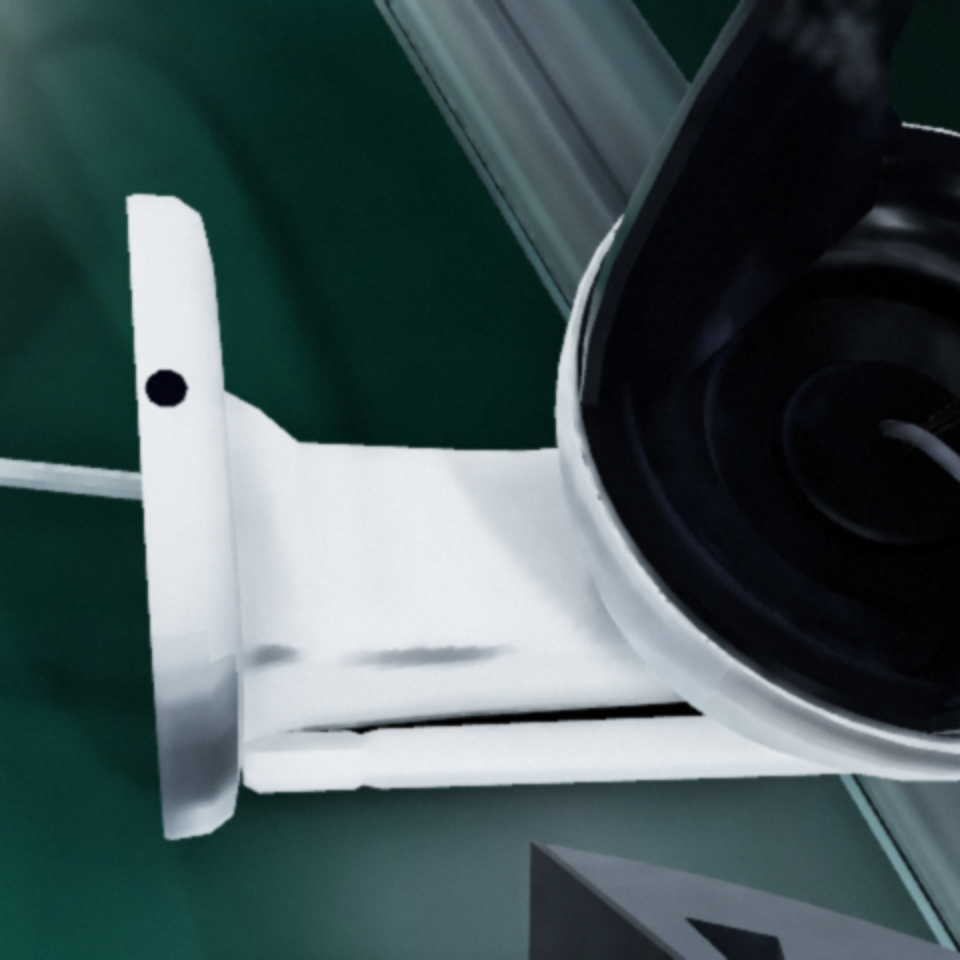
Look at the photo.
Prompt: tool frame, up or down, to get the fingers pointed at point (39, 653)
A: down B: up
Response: A: down

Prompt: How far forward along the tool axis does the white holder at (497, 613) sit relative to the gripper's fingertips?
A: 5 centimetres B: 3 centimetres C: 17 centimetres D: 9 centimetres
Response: D: 9 centimetres

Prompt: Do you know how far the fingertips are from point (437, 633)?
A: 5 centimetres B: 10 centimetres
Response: B: 10 centimetres

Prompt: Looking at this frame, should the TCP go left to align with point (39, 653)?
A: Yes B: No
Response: A: Yes

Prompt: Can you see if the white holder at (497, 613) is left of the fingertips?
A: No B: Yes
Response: A: No

